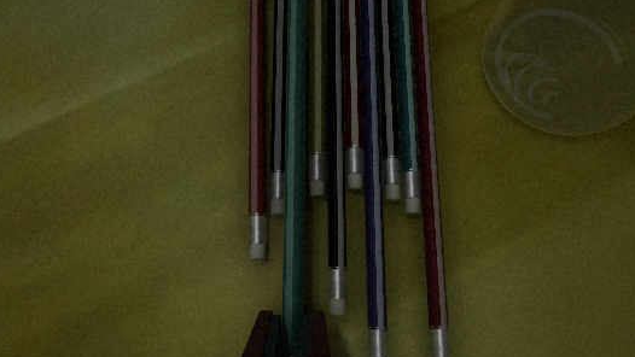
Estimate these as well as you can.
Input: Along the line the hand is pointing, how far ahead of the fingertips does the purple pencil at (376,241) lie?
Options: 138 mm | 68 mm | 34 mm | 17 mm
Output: 34 mm
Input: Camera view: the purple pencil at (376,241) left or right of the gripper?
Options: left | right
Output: right
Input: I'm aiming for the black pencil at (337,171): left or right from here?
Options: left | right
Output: right
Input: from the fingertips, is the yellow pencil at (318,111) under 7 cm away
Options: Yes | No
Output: No
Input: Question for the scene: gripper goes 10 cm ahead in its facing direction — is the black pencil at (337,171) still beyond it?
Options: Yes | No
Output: No
